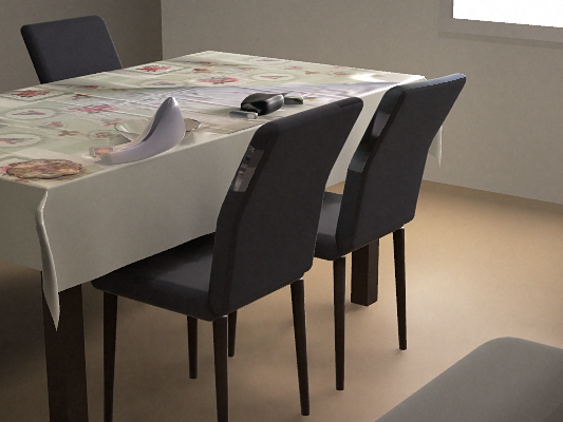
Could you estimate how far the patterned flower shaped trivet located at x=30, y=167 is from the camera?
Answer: 280 cm
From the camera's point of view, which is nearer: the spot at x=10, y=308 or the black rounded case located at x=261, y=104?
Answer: the black rounded case located at x=261, y=104
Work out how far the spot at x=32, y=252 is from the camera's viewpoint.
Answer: 272 cm
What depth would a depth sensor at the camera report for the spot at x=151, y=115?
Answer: 339 cm
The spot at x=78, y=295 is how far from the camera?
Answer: 293 cm
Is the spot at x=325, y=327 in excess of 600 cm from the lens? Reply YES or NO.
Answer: NO
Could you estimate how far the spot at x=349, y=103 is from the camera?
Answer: 293 cm
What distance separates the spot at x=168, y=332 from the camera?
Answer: 392 cm
